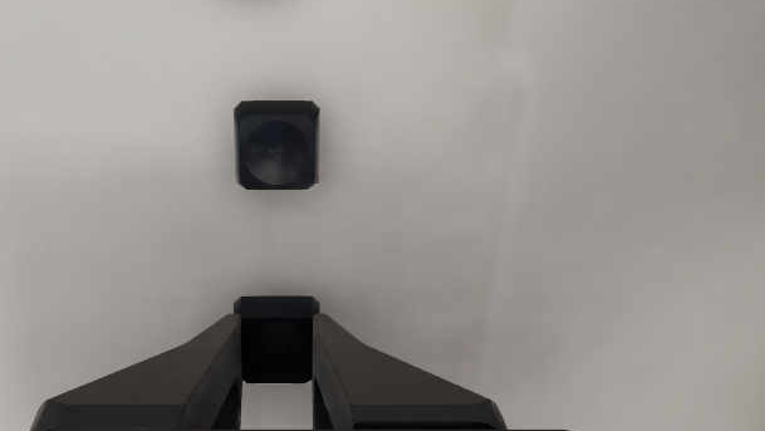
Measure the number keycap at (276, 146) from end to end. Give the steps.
Physical size ≈ 1.8 cm
Opposite edges: (276, 100), (276, 190)
Apparent size = 190 - 100 = 90 px
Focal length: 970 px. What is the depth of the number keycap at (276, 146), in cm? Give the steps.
Depth = focal length × physical size / apparent size = 970 × 1.8 / 90 = 19.4 cm
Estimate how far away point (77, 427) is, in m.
0.118
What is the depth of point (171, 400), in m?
0.125
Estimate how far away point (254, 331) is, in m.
0.194
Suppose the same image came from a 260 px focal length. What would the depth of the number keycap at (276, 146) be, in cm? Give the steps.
Depth = focal length × physical size / apparent size = 260 × 1.8 / 90 = 5.2 cm
